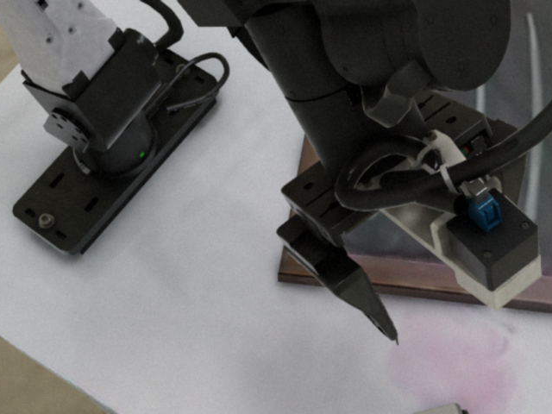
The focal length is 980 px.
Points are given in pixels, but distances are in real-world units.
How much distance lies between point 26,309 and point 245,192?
203mm

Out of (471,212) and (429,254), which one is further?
(429,254)

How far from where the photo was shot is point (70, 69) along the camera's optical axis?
0.671 m

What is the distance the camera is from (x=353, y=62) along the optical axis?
1.366ft

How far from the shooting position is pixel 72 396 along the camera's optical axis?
154.0cm

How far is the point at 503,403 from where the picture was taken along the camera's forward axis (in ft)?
2.383

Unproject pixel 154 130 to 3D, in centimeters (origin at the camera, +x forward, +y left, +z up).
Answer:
(82.5, 10.2, 6.4)

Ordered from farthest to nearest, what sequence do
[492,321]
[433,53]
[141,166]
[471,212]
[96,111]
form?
[141,166]
[492,321]
[96,111]
[471,212]
[433,53]

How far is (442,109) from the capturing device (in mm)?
513

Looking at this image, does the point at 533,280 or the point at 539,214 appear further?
the point at 539,214

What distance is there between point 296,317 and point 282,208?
0.098m

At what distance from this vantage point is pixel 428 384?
73.9 cm

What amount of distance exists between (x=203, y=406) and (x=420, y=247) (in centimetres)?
21.0

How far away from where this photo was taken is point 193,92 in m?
0.848

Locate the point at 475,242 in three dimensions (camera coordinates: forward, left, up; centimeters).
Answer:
(42.1, -8.6, -1.5)

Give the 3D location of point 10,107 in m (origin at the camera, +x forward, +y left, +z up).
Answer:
(0.892, 0.240, 0.090)

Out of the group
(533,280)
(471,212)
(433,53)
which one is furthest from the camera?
(533,280)

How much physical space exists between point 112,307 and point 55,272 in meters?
0.060

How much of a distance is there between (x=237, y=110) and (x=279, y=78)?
15.71 inches

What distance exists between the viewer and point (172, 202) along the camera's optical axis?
83.1 cm

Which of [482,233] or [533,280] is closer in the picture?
[482,233]

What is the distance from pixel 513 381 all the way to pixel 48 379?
99.5 cm

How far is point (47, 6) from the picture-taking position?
642 millimetres
